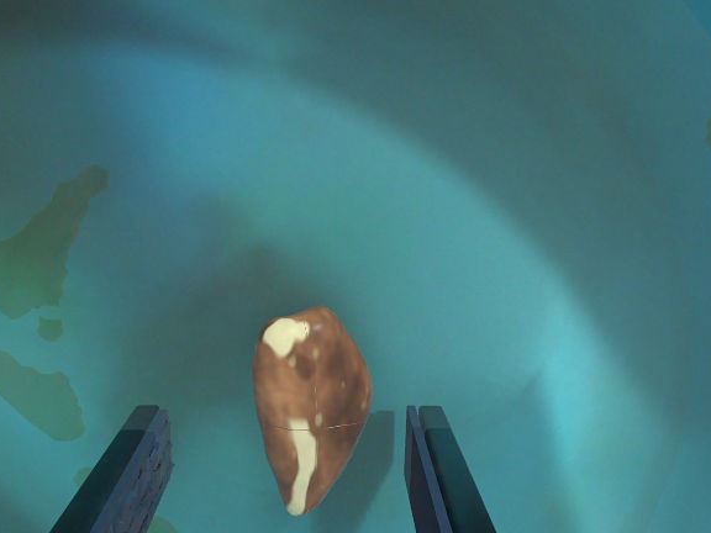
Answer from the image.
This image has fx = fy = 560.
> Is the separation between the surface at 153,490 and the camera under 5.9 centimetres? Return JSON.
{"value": false}
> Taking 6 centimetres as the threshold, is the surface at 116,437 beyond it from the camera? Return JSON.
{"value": true}
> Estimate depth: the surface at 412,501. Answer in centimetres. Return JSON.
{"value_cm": 13.0}
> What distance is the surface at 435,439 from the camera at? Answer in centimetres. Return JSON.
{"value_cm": 12.6}
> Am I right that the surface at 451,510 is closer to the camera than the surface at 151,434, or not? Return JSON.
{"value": true}
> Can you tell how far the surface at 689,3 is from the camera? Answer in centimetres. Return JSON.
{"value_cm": 10.8}
